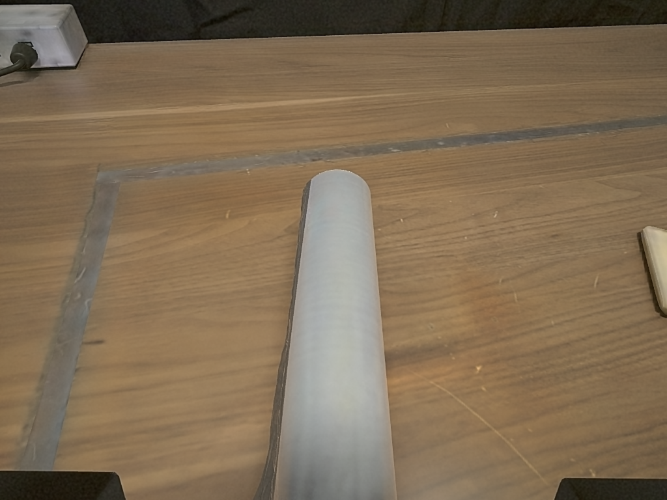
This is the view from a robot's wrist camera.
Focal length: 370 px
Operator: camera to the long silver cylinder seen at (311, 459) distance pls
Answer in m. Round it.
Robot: 0.13 m
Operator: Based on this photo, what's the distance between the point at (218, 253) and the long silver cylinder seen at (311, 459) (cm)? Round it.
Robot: 18 cm
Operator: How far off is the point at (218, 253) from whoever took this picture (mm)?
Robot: 277 mm
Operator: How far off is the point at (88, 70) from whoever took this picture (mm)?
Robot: 434 mm
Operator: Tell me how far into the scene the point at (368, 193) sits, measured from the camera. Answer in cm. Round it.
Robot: 24 cm
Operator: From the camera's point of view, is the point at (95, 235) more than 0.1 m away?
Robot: yes
